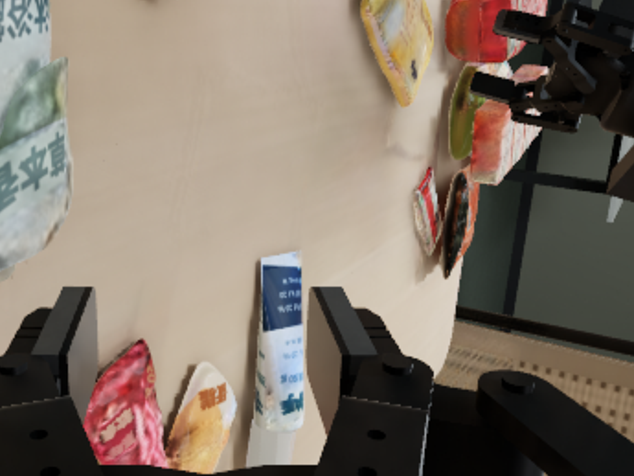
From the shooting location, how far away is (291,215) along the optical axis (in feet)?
1.973

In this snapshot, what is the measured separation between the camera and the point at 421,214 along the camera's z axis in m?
0.898

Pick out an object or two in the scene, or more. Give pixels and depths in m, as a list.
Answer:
- orange packet (210, 416): 0.499 m
- white capped container (276, 298): 0.574 m

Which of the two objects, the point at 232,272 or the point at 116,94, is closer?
the point at 116,94

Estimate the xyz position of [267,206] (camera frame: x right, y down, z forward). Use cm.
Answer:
(-3.7, -2.3, 56.0)

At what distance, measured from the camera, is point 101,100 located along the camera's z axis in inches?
14.57

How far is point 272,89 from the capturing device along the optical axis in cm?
53.4

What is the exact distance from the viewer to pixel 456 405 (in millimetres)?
135

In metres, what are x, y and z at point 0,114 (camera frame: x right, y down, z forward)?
(-0.109, -0.043, 0.256)

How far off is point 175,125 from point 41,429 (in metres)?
0.348

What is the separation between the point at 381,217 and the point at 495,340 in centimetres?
57.2

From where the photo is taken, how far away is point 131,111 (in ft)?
1.291

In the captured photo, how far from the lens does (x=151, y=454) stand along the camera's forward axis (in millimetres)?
442

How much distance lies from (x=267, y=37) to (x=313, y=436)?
0.392m

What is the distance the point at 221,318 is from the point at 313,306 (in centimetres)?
36.5

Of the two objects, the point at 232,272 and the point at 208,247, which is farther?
the point at 232,272

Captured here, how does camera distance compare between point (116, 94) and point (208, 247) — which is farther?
point (208, 247)

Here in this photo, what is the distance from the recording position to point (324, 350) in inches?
6.22
